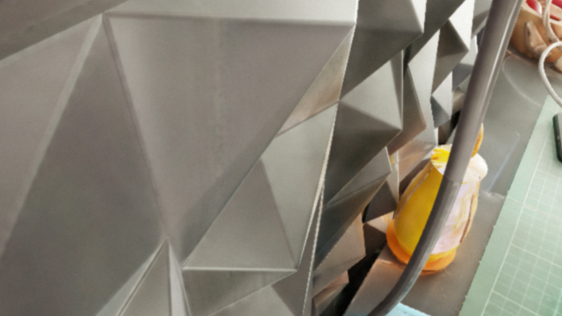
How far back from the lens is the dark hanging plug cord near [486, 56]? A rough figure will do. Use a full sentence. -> From the viewpoint of this photo, the dark hanging plug cord near [486, 56] is 8cm away.
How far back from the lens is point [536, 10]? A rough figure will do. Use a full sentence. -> From the viewpoint of this photo, point [536, 10] is 54cm away.
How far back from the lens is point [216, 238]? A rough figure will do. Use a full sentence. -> From the viewpoint of this photo, point [216, 238] is 12cm away.
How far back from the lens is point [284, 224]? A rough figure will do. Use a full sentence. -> From the viewpoint of this photo, point [284, 224] is 13cm away.
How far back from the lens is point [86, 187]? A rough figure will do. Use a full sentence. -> From the viewpoint of this photo, point [86, 187] is 6cm away.
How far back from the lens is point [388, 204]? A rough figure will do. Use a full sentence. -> From the viewpoint of this photo, point [388, 204] is 31cm away.
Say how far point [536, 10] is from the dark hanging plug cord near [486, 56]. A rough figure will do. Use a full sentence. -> Going straight from point [536, 10] to the dark hanging plug cord near [486, 56] covers 56cm.
